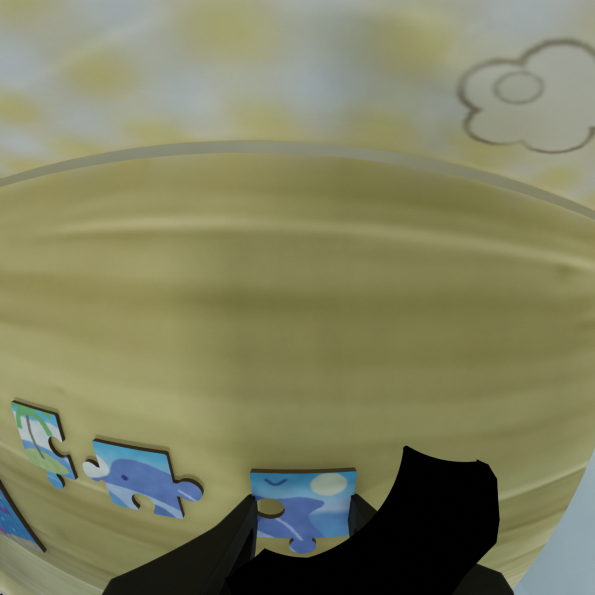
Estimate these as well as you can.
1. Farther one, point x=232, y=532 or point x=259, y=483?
Point x=259, y=483
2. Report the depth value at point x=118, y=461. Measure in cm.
Roughly 10.3 centimetres
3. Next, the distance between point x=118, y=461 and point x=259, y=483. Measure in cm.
Roughly 6.6 centimetres
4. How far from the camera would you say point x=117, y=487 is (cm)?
Roughly 10.4 centimetres
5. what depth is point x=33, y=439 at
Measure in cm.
Roughly 10.2 centimetres
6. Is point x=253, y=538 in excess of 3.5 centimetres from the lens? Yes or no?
Yes
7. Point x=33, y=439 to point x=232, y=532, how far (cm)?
Roughly 12.8 centimetres
